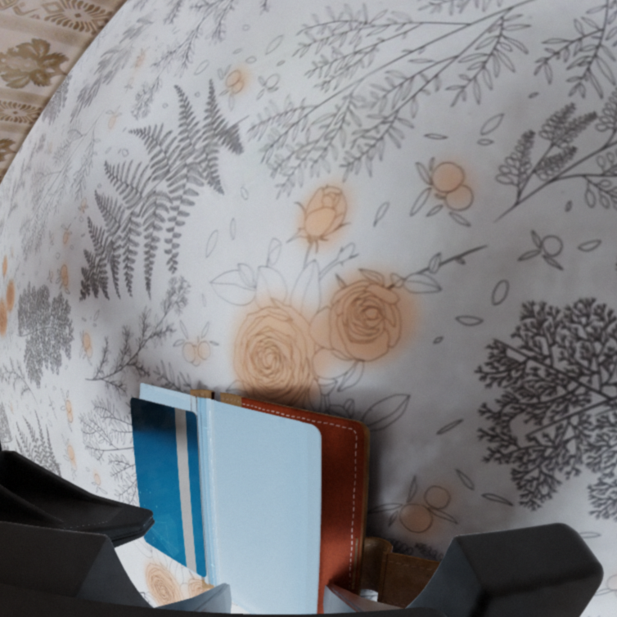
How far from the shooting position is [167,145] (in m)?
0.20

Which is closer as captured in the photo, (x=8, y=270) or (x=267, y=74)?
(x=267, y=74)

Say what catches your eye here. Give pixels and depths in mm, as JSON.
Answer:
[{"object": "blue credit card", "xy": [171, 505], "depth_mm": 189}]

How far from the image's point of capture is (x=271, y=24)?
162mm

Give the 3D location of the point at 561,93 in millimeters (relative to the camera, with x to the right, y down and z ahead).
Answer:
(73, -65, 102)

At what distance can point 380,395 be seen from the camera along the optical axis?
135 mm

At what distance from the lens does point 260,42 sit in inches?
6.50

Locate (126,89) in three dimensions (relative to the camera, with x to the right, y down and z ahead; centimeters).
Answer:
(-10.5, -13.8, 22.6)

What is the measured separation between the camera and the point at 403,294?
13.1 cm

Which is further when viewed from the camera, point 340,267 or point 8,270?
point 8,270

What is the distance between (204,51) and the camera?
18.6 cm

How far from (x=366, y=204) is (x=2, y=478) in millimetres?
187

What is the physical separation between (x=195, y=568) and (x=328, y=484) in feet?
0.34

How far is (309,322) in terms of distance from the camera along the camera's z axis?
0.496ft

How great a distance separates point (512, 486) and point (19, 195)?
0.43 meters

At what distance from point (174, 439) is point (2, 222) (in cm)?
35.2

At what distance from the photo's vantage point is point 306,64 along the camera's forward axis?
5.98 inches

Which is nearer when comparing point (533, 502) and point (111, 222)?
point (533, 502)
